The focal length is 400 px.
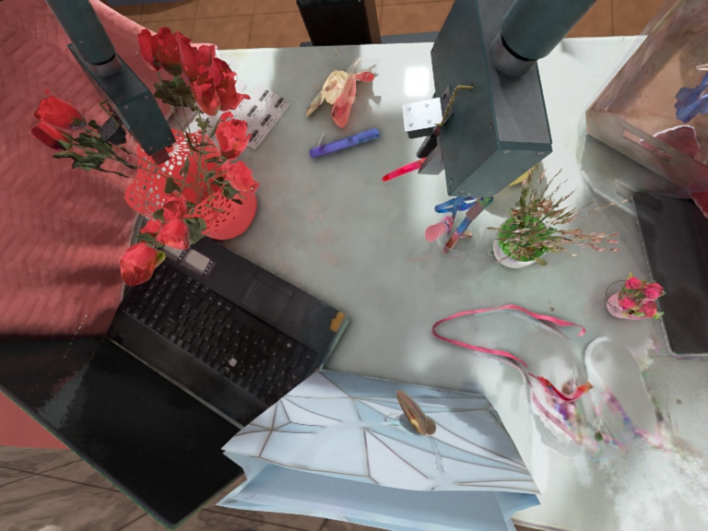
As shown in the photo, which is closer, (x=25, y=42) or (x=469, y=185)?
(x=469, y=185)

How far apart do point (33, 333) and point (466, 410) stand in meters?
0.629

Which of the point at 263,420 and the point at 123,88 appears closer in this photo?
the point at 263,420

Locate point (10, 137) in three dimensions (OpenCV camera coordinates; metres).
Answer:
(-0.457, -0.170, 0.527)

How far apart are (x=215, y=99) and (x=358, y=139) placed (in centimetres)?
28.3

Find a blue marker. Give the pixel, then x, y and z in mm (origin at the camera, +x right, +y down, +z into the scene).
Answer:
(348,141), at (-11, -225, 718)

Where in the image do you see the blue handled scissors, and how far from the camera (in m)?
(456, 201), 0.555 m

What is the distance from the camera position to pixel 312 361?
0.647 meters

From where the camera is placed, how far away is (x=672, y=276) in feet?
1.945

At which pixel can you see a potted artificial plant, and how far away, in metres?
(527, 247), 0.547 metres

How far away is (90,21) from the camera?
1.448ft

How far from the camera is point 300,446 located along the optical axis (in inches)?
14.90

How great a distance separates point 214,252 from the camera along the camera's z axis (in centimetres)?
72.0

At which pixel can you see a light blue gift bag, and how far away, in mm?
(371, 449), 382 mm

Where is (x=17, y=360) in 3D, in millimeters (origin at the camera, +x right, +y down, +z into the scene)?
(-448, 127, 528)

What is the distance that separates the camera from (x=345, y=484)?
1.309 ft

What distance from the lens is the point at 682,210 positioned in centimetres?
60.5

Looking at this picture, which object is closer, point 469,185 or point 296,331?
point 469,185

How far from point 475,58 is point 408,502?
384 millimetres

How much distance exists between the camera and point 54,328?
0.615 meters

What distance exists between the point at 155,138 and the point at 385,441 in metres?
0.477

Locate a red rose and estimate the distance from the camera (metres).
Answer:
(205, 95), 0.494 metres
